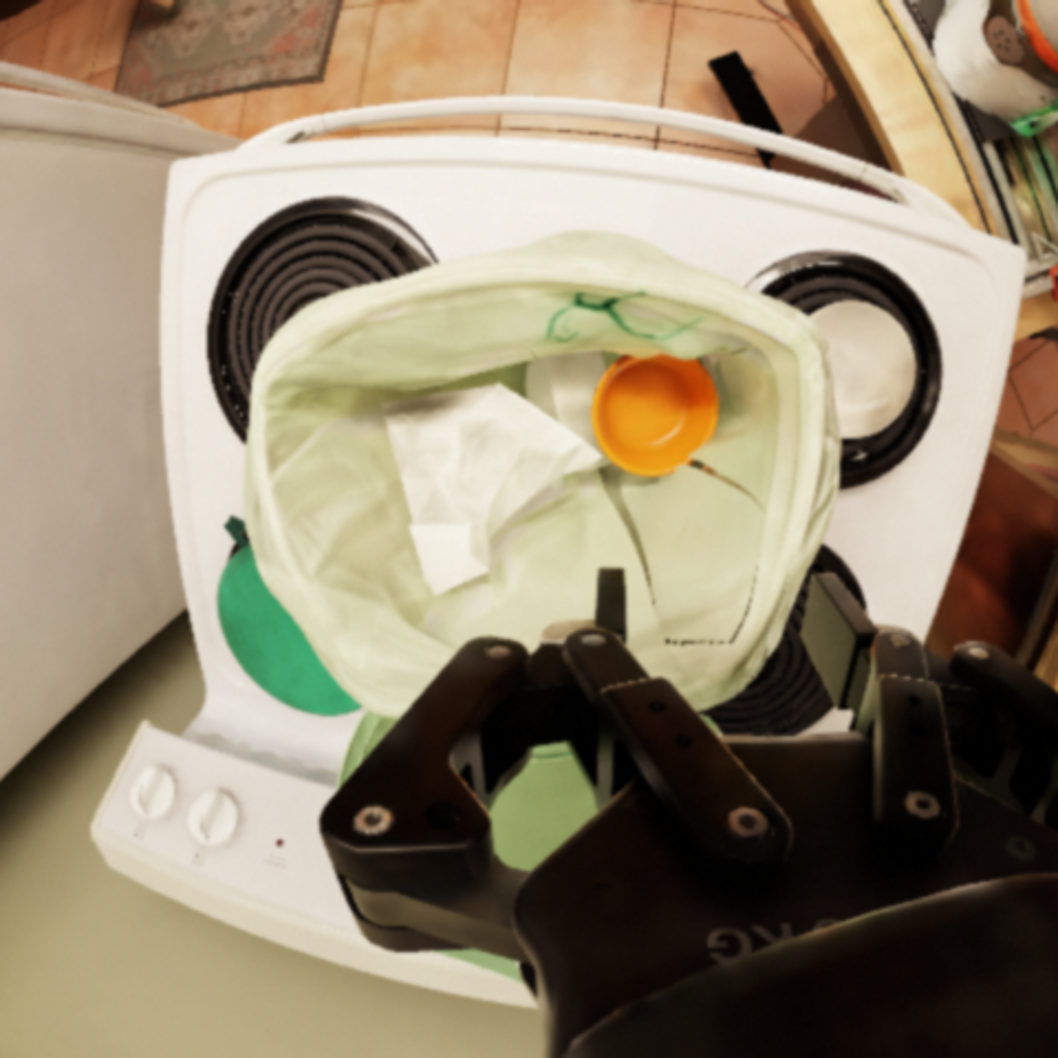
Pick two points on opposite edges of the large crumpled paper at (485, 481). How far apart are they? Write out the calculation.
Physical size ≈ 11.2 cm
Edges: (407, 499), (601, 455)
Size in pixels = √((601 − 407)² + (499 − 455)²) = 199 px
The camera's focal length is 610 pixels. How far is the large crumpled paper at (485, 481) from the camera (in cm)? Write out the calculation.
Distance from the camera = focal length × physical size ÷ size in pixels = 610 × 11.2 ÷ 199 = 34.3 cm
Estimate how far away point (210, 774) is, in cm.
45.1
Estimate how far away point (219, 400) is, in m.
0.464
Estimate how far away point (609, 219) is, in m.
0.406
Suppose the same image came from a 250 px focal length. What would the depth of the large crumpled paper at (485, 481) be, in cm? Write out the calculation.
Distance from the camera = focal length × physical size ÷ size in pixels = 250 × 11.2 ÷ 199 = 14.1 cm
